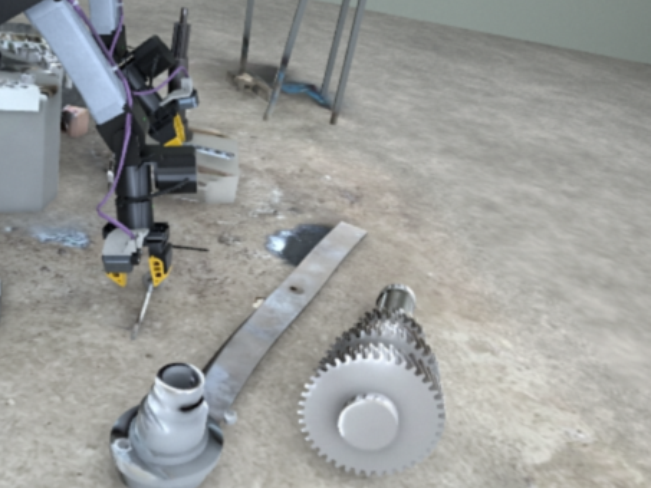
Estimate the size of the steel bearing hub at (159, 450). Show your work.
True span ~ 13.3 cm
Opposite edges: (128, 487), (204, 398)
Span in the image = sqrt((204 - 128)**2 + (487 - 398)**2) = 117 px
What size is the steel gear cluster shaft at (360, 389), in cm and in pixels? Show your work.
True span ~ 19.0 cm
Opposite edges: (297, 412), (438, 363)
Span in the image = sqrt((438 - 297)**2 + (412 - 363)**2) = 149 px
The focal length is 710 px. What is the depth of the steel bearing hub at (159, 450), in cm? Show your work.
Distance = focal length * true span / span in the image = 710 * 13.3 / 117 = 80.7 cm
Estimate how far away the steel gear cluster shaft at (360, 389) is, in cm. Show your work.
Distance = focal length * true span / span in the image = 710 * 19.0 / 149 = 90.5 cm
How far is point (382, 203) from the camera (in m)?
1.692
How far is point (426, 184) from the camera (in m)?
1.859
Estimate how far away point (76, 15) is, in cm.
96.6
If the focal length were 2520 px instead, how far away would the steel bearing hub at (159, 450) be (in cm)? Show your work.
Distance = focal length * true span / span in the image = 2520 * 13.3 / 117 = 286.5 cm
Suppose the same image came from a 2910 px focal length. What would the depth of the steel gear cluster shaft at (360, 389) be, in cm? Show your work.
Distance = focal length * true span / span in the image = 2910 * 19.0 / 149 = 371.1 cm
